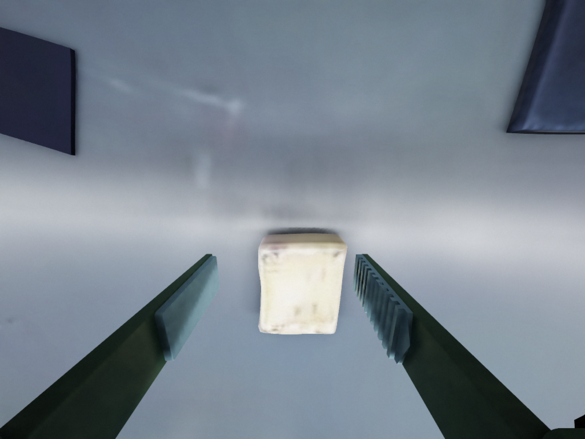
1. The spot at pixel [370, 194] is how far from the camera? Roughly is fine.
About 16 cm.
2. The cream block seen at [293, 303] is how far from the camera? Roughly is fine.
About 16 cm.
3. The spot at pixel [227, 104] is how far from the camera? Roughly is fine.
About 14 cm.
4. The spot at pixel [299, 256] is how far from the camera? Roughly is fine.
About 14 cm.
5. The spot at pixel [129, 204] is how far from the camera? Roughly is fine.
About 16 cm.
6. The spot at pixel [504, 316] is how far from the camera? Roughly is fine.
About 19 cm.
